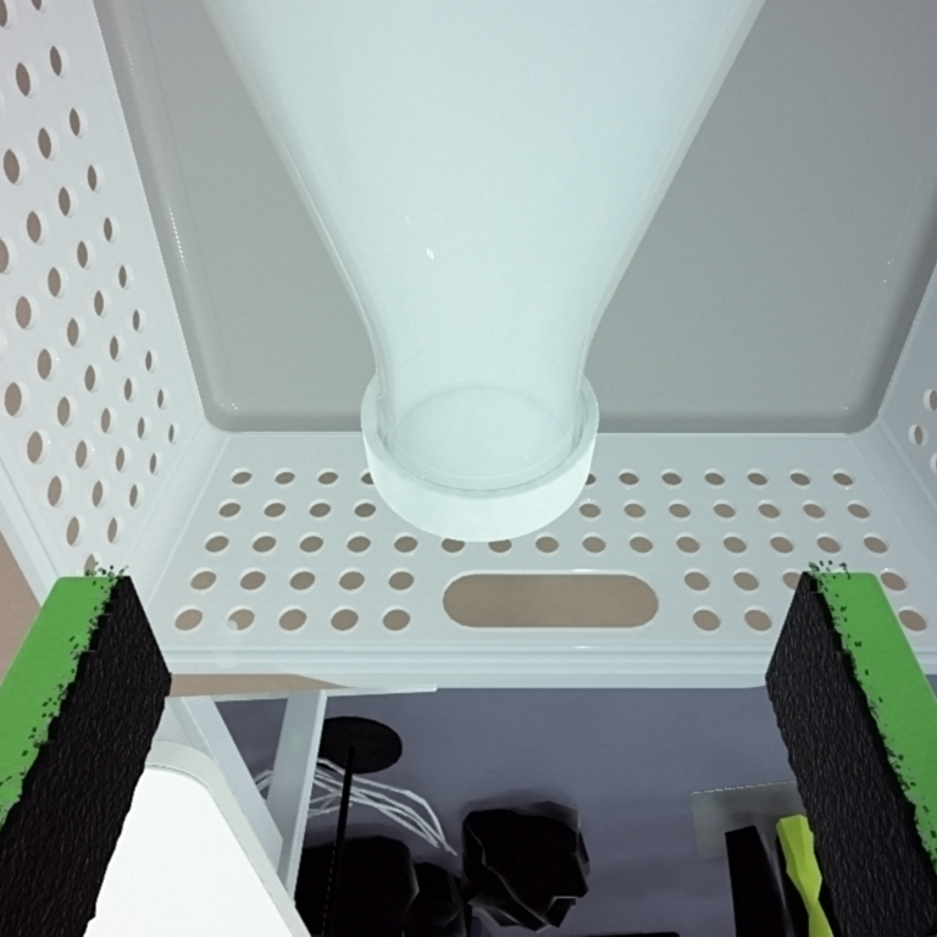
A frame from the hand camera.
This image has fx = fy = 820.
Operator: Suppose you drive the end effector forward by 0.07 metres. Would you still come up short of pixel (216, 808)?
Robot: Yes
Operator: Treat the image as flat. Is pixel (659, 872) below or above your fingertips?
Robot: Below
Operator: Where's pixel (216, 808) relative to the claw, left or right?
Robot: Left!
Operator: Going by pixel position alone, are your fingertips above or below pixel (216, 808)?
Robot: Above
